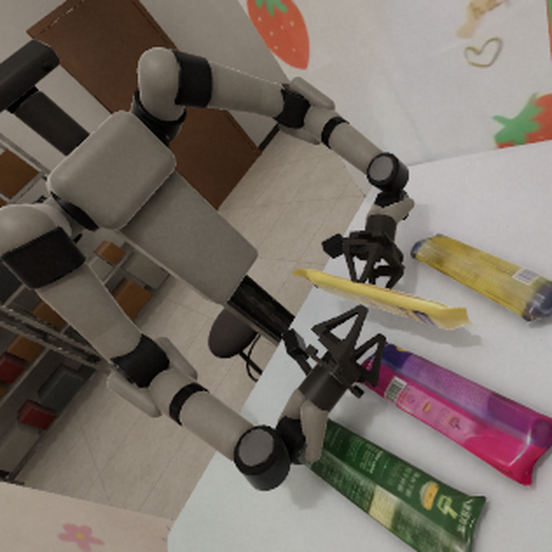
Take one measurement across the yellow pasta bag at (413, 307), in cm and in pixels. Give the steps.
Actual span ≈ 27.0 cm
Opposite edges: (312, 282), (473, 323)
Apparent span = √((473 - 312)² + (323 - 282)²) = 166 px
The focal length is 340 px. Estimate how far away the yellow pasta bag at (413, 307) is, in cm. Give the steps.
Distance = focal length · actual span / apparent span = 340 · 27.0 / 166 = 55.3 cm
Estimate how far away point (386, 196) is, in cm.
63.5
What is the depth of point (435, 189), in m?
0.81
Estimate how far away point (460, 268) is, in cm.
60.2
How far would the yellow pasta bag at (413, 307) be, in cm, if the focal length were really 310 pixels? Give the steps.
Distance = focal length · actual span / apparent span = 310 · 27.0 / 166 = 50.4 cm
